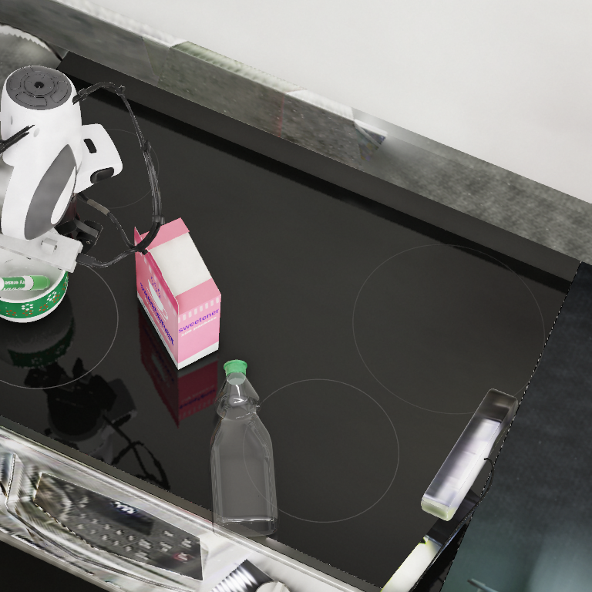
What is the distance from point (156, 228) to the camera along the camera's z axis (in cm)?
173.0

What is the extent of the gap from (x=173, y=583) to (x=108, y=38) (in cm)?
79.1

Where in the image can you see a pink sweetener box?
[193, 294]

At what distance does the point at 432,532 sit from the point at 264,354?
1.174ft

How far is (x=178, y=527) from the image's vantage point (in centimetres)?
195.7

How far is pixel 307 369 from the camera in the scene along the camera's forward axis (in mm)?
2065

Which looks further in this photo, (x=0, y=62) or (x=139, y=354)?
(x=0, y=62)

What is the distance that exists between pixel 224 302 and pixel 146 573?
383mm

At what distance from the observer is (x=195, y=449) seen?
1.999 meters

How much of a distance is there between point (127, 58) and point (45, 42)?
14.3cm

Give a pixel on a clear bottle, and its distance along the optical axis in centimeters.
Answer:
[236, 479], 192.0 centimeters

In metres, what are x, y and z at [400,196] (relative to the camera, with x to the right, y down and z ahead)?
(0.148, -0.140, 2.218)

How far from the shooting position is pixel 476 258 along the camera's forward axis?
216.7 cm

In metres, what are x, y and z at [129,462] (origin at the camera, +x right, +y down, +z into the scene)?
(-0.211, 0.210, 1.984)

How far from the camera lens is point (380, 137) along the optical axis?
2152 mm

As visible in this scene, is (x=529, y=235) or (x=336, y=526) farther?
(x=529, y=235)

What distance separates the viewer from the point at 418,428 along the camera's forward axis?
80.02 inches

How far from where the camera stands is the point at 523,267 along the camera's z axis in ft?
7.101
